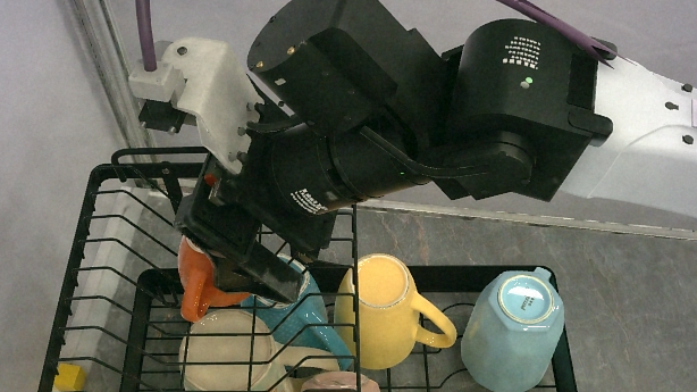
Operator: In this image, is the yellow cup seen at (387, 306) over 120 cm away from the camera?
Robot: no
Operator: At what distance from the camera does the black dish rack seen at (170, 284) appear in centimetres? Number only.
Robot: 75.7
Operator: checking depth order, pixel (392, 39) or the light blue cup seen at (500, 331) nearer the camera?
Robot: pixel (392, 39)
Operator: Compute the depth of pixel (452, 80) in camera coordinates. (Unit: centimetres) Number only.
Robot: 41.5
Operator: Looking at this photo, what's the depth of pixel (502, 216) in centimetres? Number only.
Robot: 89.1
